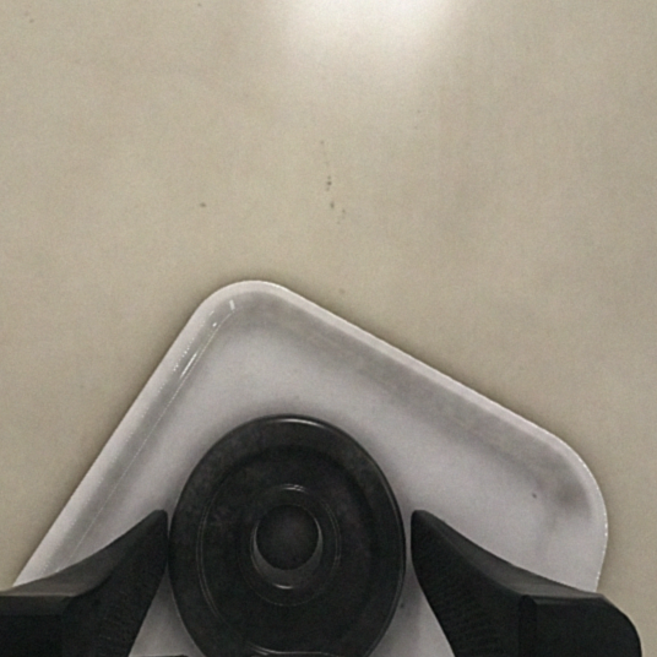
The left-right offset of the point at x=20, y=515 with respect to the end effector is 12 centimetres left.
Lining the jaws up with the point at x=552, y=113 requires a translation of 17 centimetres right and 22 centimetres up.
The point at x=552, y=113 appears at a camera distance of 22 centimetres.
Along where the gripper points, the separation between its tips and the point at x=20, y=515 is 1 centimetre.
